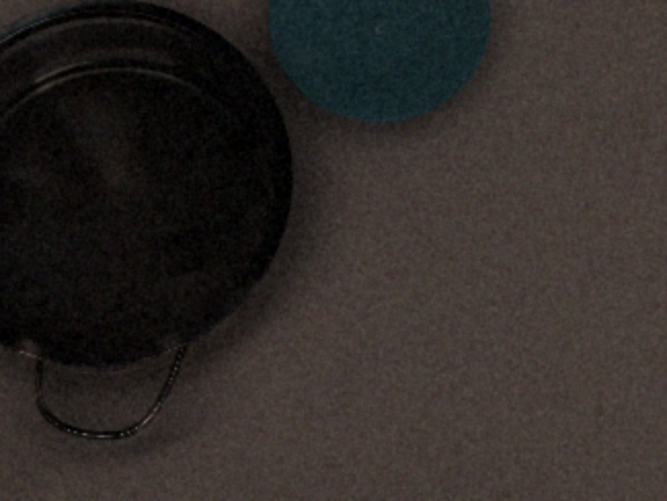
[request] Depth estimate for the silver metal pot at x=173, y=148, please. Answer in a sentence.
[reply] I'd say 61.0 cm.
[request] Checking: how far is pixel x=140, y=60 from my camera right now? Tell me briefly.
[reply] Looks like 61.5 cm.
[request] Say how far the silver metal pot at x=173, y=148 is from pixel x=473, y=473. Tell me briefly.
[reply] Just about 11.7 cm.
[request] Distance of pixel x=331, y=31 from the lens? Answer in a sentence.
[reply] That's 61.9 cm.
